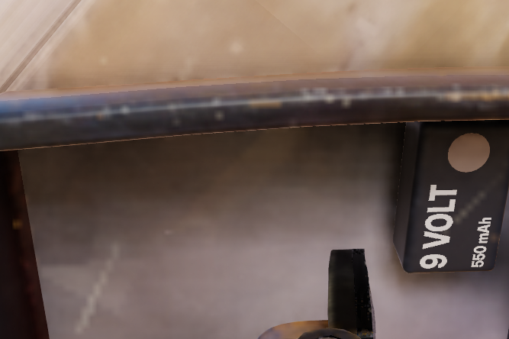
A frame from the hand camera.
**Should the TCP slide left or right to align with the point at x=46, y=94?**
left

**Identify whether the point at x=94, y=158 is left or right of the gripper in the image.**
left

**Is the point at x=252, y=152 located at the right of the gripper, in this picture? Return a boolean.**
false

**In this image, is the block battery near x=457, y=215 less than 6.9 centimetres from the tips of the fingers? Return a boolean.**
true

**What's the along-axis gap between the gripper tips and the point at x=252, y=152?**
around 2.2 inches

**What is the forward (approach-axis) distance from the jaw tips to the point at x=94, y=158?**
around 1.9 inches

